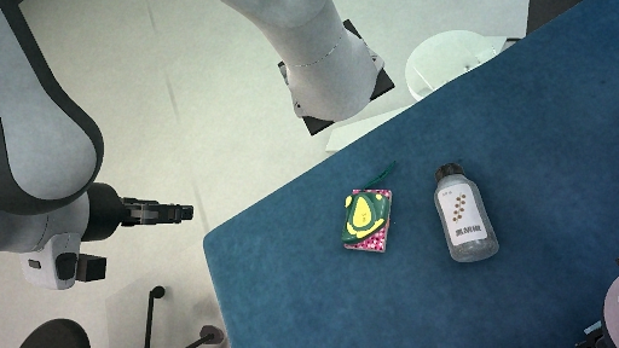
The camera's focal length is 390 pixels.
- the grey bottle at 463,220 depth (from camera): 48.7 cm
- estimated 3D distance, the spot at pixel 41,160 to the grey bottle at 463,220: 44.7 cm
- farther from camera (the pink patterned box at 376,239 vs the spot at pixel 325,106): the spot at pixel 325,106
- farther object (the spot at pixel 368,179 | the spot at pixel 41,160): the spot at pixel 368,179
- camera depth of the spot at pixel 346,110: 67.6 cm
